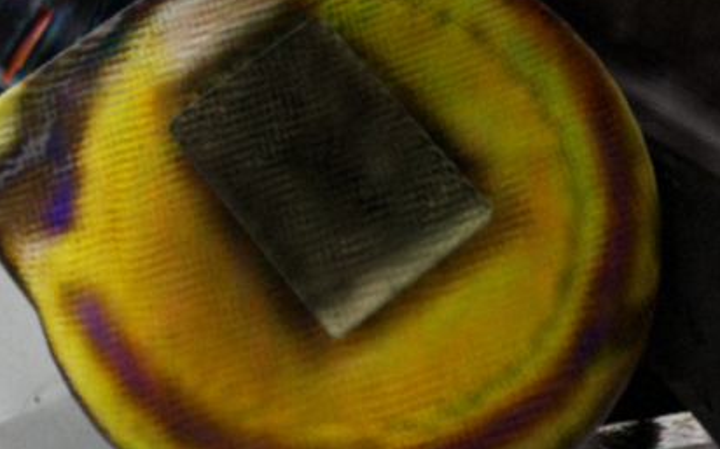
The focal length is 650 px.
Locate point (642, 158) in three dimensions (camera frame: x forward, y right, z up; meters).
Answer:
(0.075, 0.030, 0.007)

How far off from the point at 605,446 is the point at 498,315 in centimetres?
6.6

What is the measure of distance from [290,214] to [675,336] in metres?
0.045

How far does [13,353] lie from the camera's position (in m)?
0.707

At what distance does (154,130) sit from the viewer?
2.69 inches

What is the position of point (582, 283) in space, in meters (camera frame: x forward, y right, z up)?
(0.069, 0.022, -0.006)

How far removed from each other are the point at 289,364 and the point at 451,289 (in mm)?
18

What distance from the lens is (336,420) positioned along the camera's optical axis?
62mm

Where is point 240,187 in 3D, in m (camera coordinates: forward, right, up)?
(0.064, -0.012, 0.003)

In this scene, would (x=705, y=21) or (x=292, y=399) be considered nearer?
(x=292, y=399)

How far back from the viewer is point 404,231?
0.210 feet

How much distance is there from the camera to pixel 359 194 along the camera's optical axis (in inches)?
2.55

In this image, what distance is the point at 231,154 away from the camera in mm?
65

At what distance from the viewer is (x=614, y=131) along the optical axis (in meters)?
0.074

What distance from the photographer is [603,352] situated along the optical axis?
68mm

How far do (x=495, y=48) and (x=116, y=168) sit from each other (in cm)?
4.3

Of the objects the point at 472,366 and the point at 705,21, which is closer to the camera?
the point at 472,366

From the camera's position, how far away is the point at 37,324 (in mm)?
705

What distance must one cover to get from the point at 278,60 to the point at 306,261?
0.021 metres
